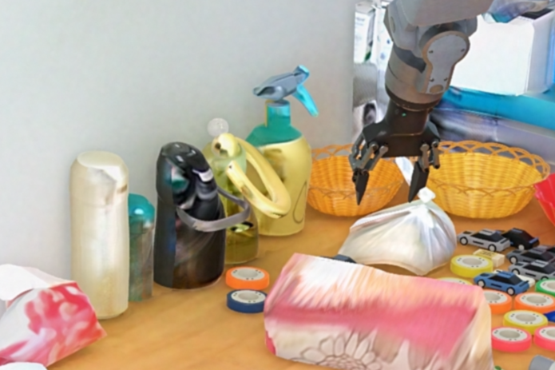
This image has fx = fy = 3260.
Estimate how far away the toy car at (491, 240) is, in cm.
432.6
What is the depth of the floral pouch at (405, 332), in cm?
383.9
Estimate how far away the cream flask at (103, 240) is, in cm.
382.2
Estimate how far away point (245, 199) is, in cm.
408.4
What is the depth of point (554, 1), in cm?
440.9
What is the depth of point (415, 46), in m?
3.763
